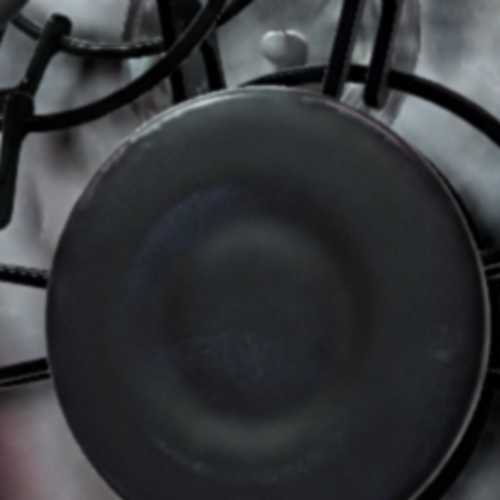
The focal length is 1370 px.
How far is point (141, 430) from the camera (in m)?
0.301
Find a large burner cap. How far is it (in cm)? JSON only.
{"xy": [226, 351], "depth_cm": 29.6}
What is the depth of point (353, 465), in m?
0.280
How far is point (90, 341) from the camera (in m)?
0.309
